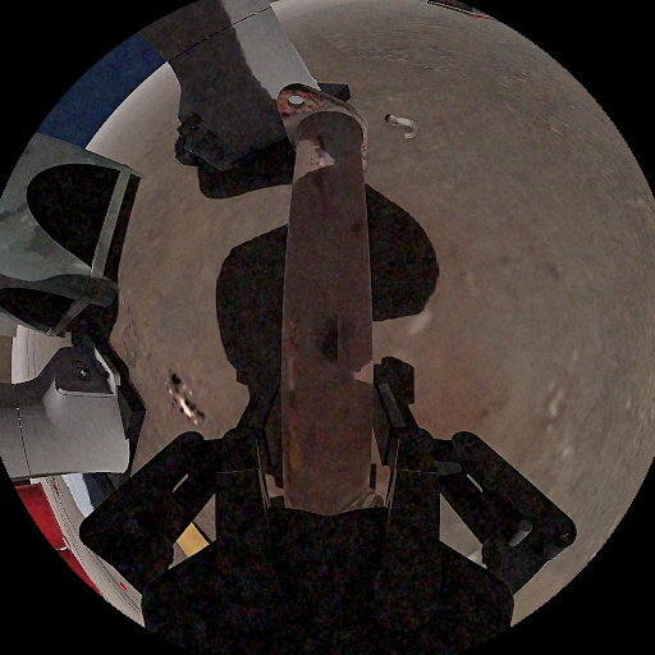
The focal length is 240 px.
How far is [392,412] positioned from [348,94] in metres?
0.345

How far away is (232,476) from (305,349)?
0.055 metres

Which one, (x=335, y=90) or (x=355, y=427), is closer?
(x=355, y=427)

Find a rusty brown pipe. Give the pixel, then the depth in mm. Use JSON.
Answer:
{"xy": [342, 284], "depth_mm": 98}

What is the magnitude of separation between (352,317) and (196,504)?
0.311ft

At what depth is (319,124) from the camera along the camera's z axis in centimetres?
11.3

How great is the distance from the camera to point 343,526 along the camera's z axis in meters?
0.045

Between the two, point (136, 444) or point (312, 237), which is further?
point (136, 444)

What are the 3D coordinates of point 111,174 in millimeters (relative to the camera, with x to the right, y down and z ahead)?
(-389, -276, 249)

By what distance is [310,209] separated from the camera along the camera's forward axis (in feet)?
0.341

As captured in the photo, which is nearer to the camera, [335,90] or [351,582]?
[351,582]

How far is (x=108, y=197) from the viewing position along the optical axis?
247mm

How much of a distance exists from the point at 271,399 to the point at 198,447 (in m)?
0.039

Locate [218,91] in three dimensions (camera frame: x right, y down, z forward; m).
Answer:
(-0.096, -0.208, 0.124)

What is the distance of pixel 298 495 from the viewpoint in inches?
3.44

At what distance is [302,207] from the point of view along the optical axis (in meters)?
0.106

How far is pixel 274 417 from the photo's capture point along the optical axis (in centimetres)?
9.8

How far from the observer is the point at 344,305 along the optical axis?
97 millimetres
